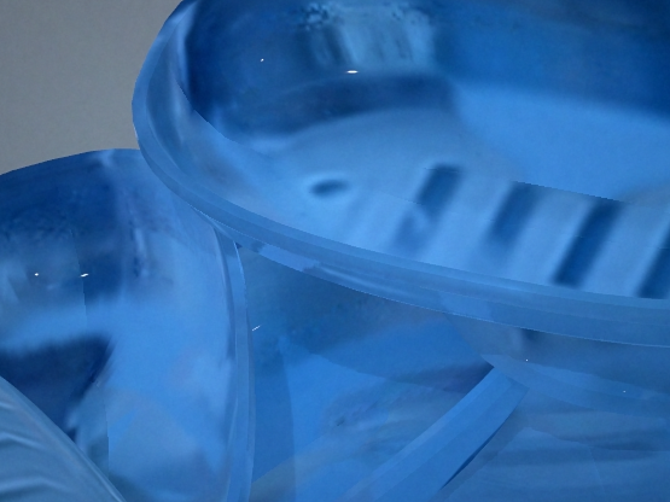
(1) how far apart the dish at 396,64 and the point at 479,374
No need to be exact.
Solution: 0.05 metres.
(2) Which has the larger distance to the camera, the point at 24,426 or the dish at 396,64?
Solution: The dish at 396,64.
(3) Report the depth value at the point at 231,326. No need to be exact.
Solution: 0.47 metres.
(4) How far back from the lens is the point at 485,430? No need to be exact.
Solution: 0.47 metres.
